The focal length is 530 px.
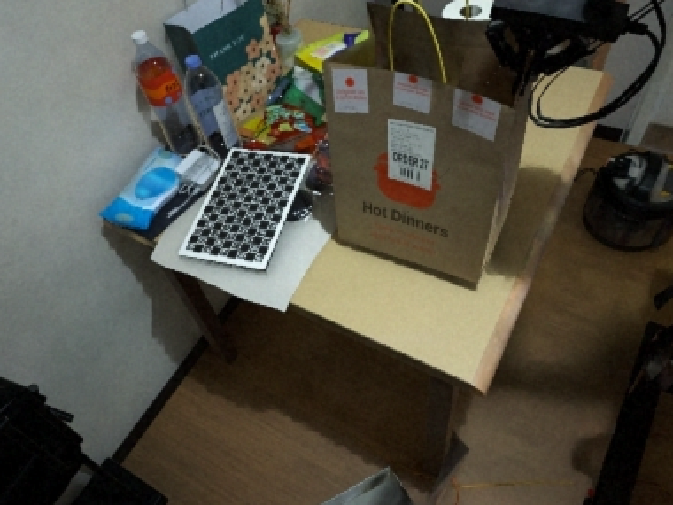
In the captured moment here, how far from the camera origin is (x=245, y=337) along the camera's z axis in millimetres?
1854

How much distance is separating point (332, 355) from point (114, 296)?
0.736 meters

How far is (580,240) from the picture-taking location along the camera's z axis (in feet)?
6.383

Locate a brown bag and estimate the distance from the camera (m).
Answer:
(392,147), 0.843 m

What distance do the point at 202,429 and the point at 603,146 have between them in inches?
74.10

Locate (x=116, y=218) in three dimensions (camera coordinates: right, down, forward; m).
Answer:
(-0.491, -0.075, 1.158)

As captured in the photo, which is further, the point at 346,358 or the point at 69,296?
the point at 346,358

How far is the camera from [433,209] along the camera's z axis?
2.919 ft

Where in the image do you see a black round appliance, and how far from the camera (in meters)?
[638, 211], 1.723 meters

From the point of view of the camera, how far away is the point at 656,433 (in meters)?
1.531

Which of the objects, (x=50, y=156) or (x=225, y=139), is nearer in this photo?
(x=50, y=156)

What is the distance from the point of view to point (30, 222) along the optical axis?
1076 mm

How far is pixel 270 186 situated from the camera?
1152 millimetres

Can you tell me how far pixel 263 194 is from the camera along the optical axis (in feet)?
3.755

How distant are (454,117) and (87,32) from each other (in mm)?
776

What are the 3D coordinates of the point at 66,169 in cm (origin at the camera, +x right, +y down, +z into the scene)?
(-57.9, -17.8, 110.9)

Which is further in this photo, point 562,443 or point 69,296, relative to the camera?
point 562,443

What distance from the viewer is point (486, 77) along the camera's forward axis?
876mm

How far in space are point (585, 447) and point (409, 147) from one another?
115.2 centimetres

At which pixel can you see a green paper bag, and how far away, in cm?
(234, 23), 120.3 cm
